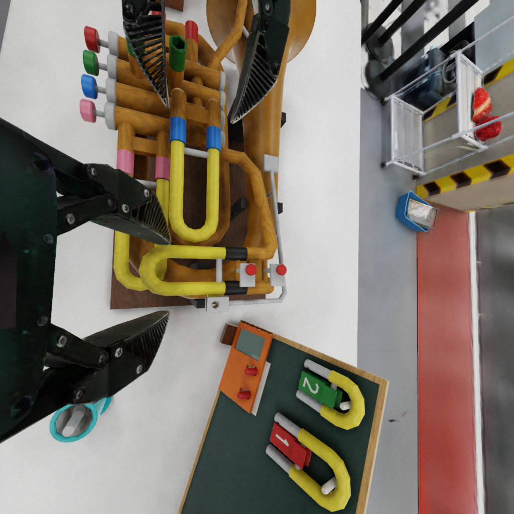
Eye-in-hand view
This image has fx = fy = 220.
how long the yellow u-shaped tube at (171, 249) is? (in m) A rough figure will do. 0.07 meters
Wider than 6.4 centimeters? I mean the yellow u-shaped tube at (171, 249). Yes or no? No
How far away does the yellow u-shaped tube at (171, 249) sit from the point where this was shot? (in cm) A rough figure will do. 20 centimeters
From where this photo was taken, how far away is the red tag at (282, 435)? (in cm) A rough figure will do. 25 centimeters
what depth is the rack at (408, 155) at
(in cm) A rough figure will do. 157 centimeters
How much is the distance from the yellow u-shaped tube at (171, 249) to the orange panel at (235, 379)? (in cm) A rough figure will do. 23 centimeters
